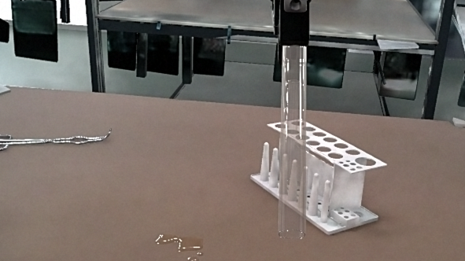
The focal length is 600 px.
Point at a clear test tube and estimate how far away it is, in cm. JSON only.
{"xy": [292, 69], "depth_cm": 42.8}
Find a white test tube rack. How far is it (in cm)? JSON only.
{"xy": [348, 192], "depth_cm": 93.1}
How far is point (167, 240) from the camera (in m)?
0.840
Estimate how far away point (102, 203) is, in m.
0.929
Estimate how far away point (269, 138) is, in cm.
122.5
